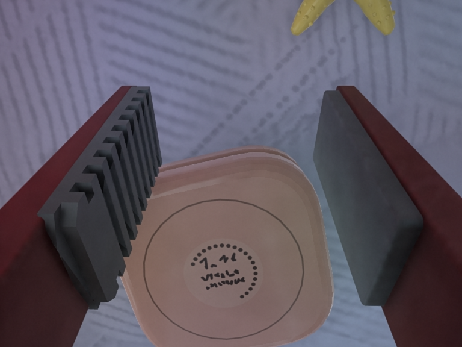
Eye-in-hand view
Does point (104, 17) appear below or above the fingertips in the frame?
above
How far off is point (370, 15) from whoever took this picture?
3.9 inches
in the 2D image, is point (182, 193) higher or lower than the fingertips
lower
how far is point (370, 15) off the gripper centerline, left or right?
right 1.6 inches
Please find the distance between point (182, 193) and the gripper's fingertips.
1.2 inches
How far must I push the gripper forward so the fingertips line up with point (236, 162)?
0.5 inches
